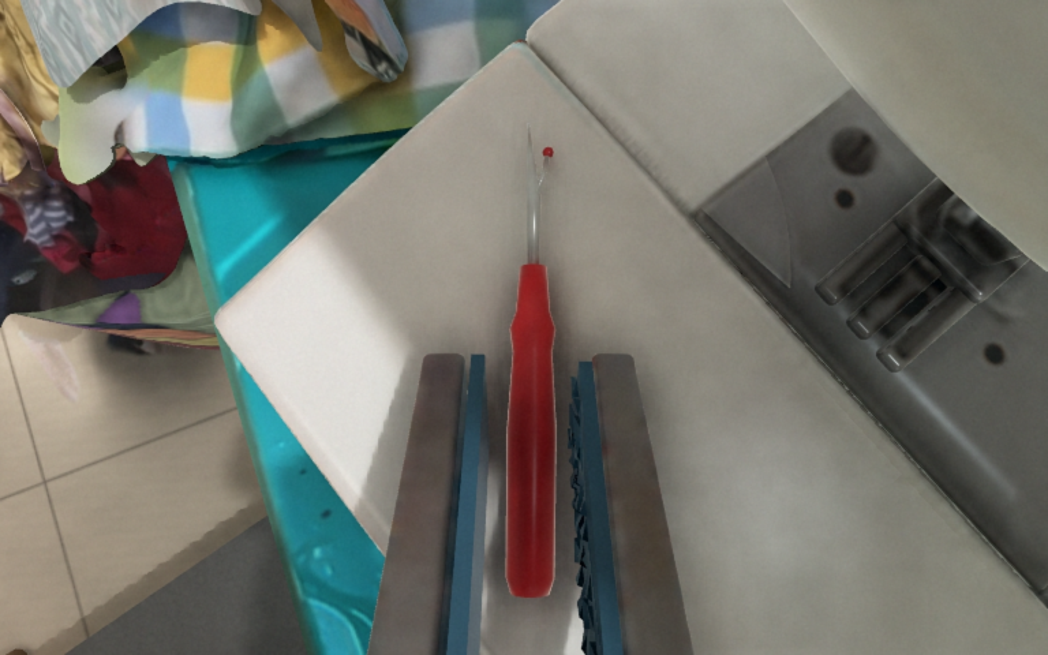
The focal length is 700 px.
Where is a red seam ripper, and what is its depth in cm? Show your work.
Pixel: (523, 431)
Endpoints: (531, 138), (531, 597)
Size in the image = 597 − 138 = 459 px
True size ≈ 7.8 cm
Depth = focal length × true size ÷ size in the image = 700 × 7.8 ÷ 459 = 11.9 cm
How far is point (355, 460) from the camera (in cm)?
12.3
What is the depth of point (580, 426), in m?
0.094
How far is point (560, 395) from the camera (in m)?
0.122
